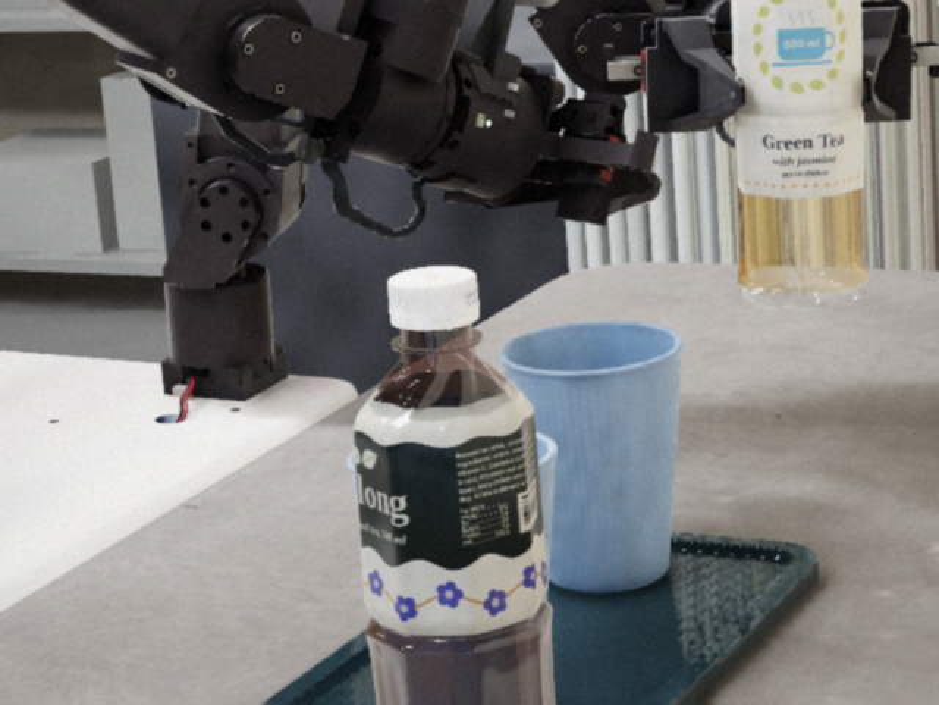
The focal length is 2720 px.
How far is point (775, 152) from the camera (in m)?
1.31
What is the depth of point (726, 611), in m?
1.18
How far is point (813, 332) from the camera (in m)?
1.64
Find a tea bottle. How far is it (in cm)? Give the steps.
Pixel: (800, 250)
Edge pixels: (736, 156), (864, 153)
Size in pixels = sqrt((864 - 736)**2 + (156 - 153)**2) = 128 px
True size ~ 6.1 cm
Depth = focal length * true size / size in pixels = 2720 * 6.1 / 128 = 129.6 cm
